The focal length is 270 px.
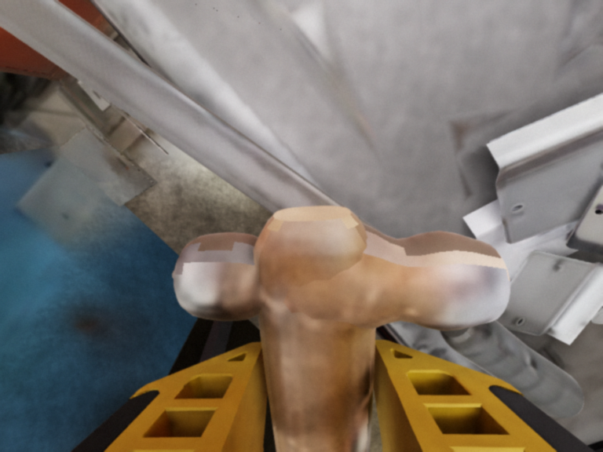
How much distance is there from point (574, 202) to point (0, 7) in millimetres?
276

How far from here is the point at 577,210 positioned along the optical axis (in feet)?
0.473

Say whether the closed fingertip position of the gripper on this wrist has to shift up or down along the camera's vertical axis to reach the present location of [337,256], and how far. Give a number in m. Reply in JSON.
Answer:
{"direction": "up", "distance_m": 0.035}

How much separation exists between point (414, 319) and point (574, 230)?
14.0 centimetres

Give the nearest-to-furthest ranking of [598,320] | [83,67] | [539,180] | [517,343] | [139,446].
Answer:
[139,446]
[83,67]
[539,180]
[517,343]
[598,320]

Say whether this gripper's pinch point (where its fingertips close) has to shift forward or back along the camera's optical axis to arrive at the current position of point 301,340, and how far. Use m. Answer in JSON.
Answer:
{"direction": "back", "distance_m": 0.026}

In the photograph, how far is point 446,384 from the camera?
0.066m

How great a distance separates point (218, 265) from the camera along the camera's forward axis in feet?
0.206

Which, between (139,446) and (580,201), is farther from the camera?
(580,201)

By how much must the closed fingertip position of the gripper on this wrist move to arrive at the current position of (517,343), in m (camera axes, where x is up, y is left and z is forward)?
(-0.031, -0.128, 0.077)

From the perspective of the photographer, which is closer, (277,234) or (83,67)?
(277,234)

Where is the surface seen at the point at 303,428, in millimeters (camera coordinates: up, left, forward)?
(-56, -1, 75)

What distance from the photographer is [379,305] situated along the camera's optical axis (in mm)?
61

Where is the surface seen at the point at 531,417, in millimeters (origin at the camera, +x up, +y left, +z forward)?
(-35, -42, 49)

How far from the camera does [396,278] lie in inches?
2.40

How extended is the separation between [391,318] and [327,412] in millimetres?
32

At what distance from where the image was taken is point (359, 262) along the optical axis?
59mm

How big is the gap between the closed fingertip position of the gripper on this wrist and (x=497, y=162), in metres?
0.120

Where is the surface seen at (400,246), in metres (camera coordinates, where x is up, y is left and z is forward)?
(-0.005, -0.024, 0.066)

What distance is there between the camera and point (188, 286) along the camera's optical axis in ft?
0.207

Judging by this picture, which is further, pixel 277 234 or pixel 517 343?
pixel 517 343

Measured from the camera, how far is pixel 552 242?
0.541 feet

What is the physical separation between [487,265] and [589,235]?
14.0cm

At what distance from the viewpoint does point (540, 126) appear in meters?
0.127

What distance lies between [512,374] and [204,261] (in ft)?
0.660

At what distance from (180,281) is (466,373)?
71 millimetres

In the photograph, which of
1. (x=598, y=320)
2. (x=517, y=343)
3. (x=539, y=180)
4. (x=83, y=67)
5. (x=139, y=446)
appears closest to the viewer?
(x=139, y=446)
